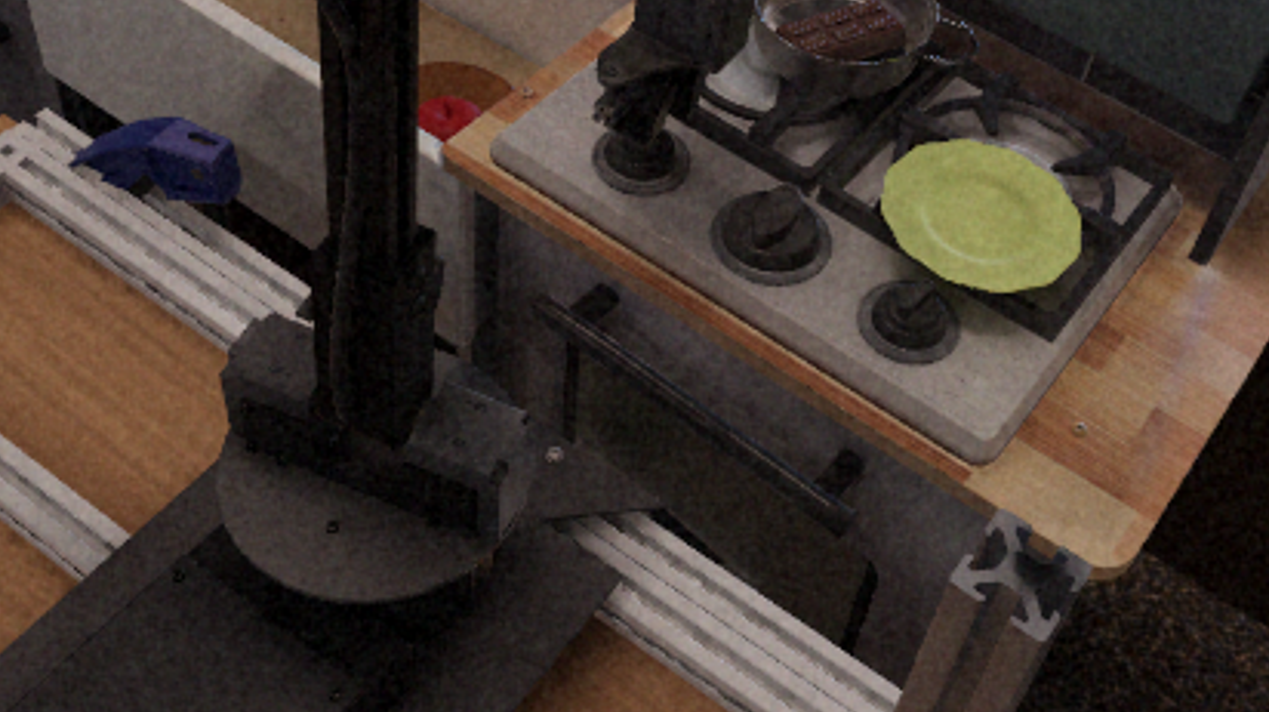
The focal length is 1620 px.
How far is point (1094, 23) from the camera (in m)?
0.838
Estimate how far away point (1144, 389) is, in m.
0.767
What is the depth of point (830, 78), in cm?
81.4
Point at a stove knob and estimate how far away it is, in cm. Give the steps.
Pixel: (765, 245)
Edge pixels: (723, 244), (819, 219)
Apparent span = sqrt((819 - 723)^2 + (244 - 219)^2) = 99 px
Actual span ≈ 4.8 cm
Depth = focal length * actual span / apparent span = 1620 * 4.8 / 99 = 78.5 cm
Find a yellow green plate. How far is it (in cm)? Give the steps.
Pixel: (947, 208)
Edge pixels: (884, 193), (1080, 239)
Apparent span = sqrt((1080 - 884)^2 + (239 - 193)^2) = 201 px
Actual span ≈ 9.6 cm
Depth = focal length * actual span / apparent span = 1620 * 9.6 / 201 = 77.4 cm
